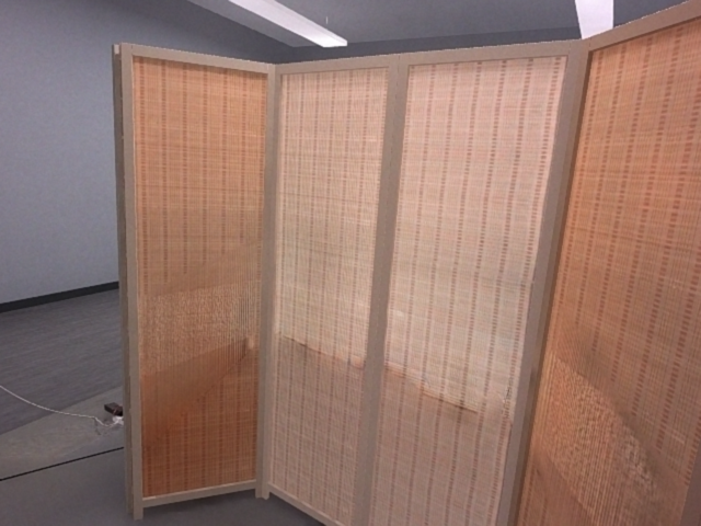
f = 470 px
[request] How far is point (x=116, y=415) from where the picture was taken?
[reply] About 8.0 ft.
